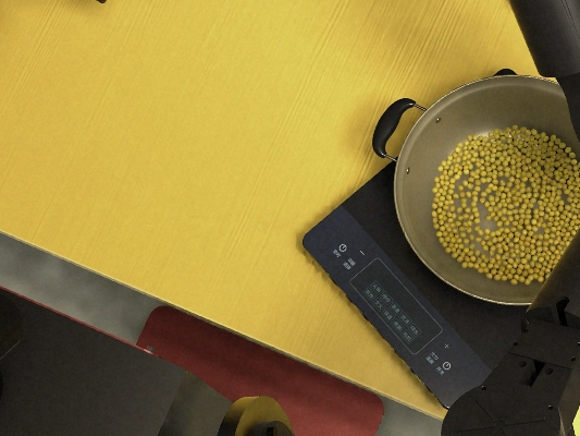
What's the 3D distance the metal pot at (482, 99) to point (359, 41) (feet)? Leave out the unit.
0.7
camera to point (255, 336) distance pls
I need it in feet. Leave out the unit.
4.6
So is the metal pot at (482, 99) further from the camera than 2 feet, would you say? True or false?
True
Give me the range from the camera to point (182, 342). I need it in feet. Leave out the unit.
7.0
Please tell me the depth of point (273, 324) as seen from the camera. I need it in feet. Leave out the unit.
4.6
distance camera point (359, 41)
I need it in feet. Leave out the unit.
4.9
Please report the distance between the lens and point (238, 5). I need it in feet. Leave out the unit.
5.0
